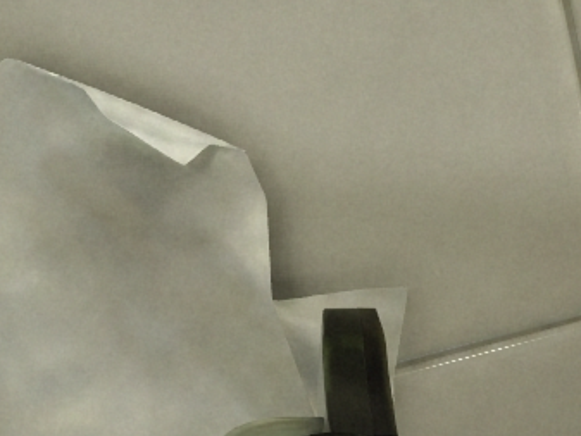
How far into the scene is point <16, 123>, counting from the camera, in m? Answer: 0.242 m
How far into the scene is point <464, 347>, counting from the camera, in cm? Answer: 26.9 cm
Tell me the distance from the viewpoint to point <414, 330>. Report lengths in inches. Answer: 10.5 in
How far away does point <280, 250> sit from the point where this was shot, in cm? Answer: 25.9 cm
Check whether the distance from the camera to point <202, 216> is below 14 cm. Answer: no
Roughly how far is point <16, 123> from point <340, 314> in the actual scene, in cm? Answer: 10.5 cm
